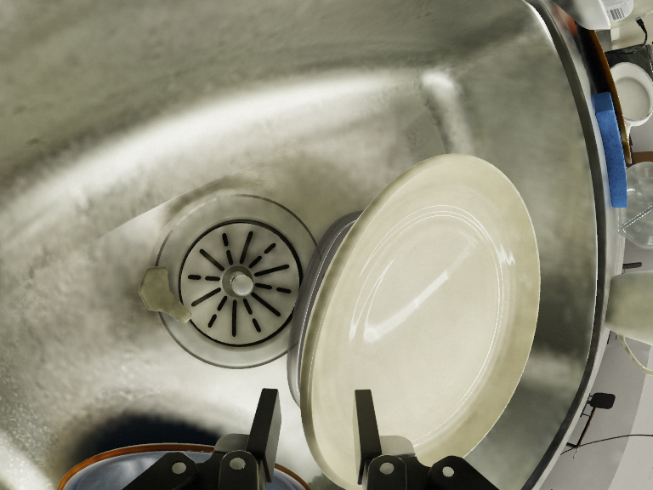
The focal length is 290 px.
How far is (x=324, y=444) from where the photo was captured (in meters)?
0.12

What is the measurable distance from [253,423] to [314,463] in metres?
0.18

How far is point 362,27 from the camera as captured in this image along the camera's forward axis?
0.14 meters

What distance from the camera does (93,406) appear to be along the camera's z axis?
0.410 feet

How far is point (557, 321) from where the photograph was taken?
25.6 centimetres

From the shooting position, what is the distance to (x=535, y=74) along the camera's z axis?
0.18 metres

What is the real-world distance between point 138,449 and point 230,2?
0.740 feet

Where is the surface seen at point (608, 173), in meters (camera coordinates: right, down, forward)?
(0.298, -0.075, 0.195)

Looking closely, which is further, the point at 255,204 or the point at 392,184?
the point at 255,204

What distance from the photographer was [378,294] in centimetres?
15.1

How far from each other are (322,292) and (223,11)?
11.6 centimetres

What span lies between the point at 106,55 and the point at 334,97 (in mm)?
157

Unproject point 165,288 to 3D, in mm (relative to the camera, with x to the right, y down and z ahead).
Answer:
(-96, 26, 153)

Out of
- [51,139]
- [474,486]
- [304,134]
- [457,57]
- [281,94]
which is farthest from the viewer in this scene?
[457,57]

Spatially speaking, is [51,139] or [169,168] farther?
[169,168]

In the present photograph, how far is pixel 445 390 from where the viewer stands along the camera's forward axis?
18.6 centimetres

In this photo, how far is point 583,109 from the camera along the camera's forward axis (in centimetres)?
15.4
